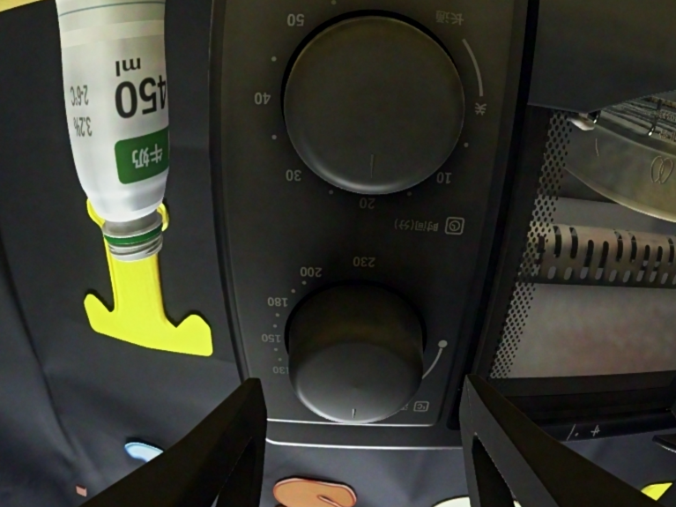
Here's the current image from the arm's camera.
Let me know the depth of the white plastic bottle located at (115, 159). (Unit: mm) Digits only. 219
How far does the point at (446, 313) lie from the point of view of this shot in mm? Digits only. 117
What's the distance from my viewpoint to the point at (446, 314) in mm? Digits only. 117
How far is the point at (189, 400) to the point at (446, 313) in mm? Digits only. 835
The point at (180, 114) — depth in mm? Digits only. 591
